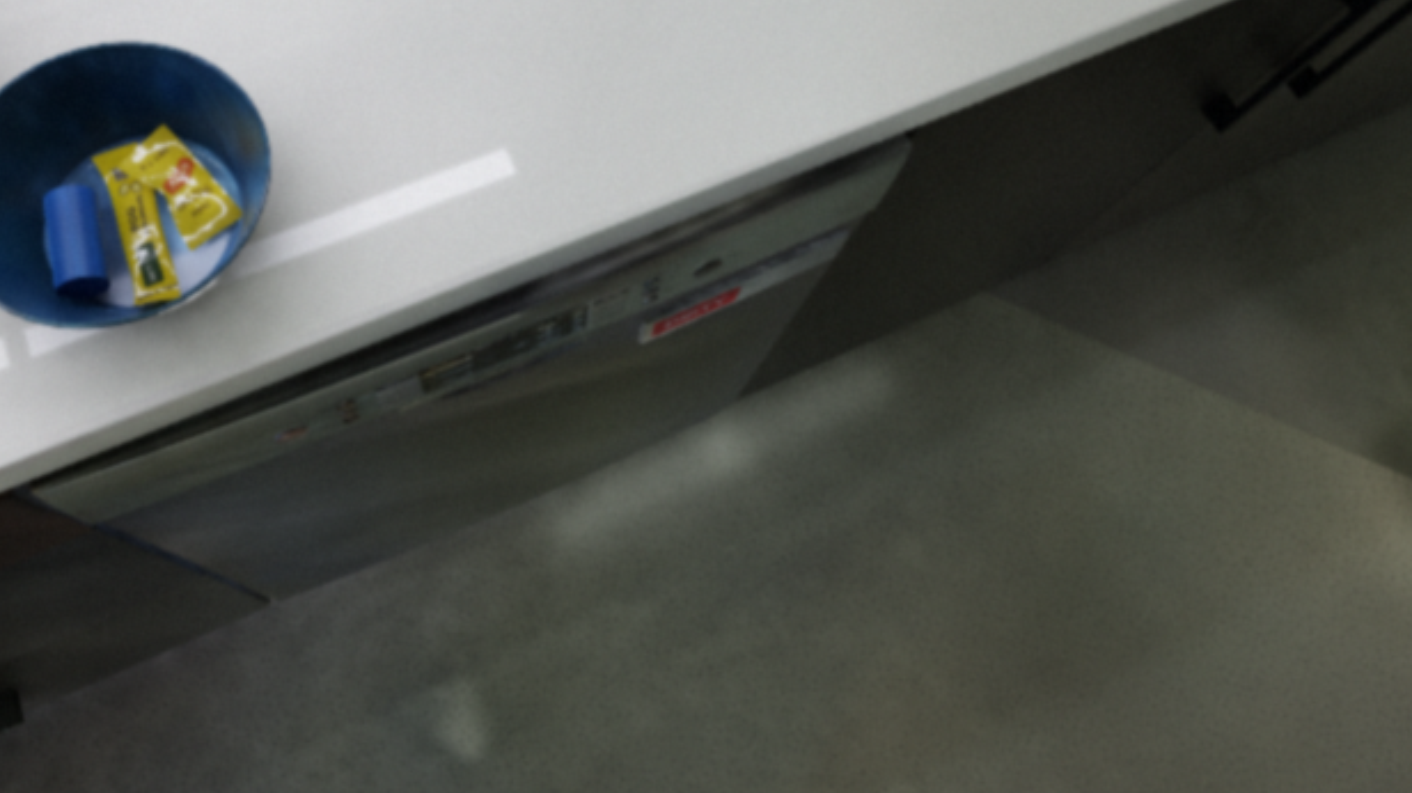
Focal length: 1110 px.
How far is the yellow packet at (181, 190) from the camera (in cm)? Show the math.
True size ~ 7.5 cm
Edges: (141, 144), (217, 232)
Size in pixels = sqrt((217 - 141)**2 + (232 - 144)**2) = 116 px
Depth = focal length * true size / size in pixels = 1110 * 7.5 / 116 = 71.8 cm
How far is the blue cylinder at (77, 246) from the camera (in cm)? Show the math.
True size ~ 6.6 cm
Edges: (69, 185), (84, 297)
Size in pixels = sqrt((84 - 69)**2 + (297 - 185)**2) = 113 px
Depth = focal length * true size / size in pixels = 1110 * 6.6 / 113 = 64.8 cm
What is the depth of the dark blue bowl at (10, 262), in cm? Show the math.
True size ~ 16.8 cm
Edges: (106, 43), (106, 327)
Size in pixels = 327 - 43 = 284 px
Depth = focal length * true size / size in pixels = 1110 * 16.8 / 284 = 65.7 cm
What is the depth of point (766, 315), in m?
1.01
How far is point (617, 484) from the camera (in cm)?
148.2
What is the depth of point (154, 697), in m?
1.36
